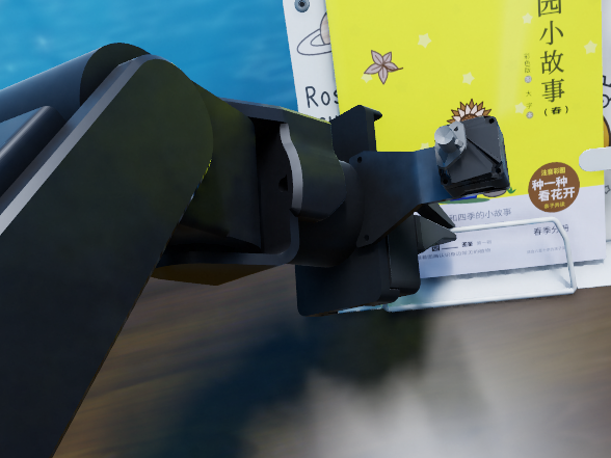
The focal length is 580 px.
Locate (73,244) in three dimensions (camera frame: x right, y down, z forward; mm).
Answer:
(-58, 4, 147)

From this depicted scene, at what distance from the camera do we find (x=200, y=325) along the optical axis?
1.332 ft

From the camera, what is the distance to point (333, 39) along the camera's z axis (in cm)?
37.1

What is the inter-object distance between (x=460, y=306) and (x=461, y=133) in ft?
0.567

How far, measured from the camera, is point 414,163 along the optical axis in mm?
263

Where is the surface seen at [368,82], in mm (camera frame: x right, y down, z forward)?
(40, -92, 372)

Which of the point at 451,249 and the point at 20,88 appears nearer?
the point at 20,88

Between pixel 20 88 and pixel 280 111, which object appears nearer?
pixel 20 88

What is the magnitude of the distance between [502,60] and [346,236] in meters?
0.165

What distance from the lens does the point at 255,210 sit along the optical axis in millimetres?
250

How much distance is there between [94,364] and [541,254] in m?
0.314

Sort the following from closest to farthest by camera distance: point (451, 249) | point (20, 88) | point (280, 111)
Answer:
point (20, 88) < point (280, 111) < point (451, 249)

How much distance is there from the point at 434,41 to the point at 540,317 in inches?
7.22

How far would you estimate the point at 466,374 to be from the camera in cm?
33.8

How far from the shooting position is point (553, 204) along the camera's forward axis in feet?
1.222

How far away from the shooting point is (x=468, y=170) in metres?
0.231

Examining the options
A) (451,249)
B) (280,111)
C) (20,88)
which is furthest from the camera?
(451,249)

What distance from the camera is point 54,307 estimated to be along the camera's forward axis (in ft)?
0.455

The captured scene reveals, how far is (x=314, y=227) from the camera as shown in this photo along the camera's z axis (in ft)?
0.883

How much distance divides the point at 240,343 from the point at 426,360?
0.406ft

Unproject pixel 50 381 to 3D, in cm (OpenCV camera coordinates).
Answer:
(-5.8, 3.5, 13.4)

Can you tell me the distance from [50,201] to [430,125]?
27.4 cm
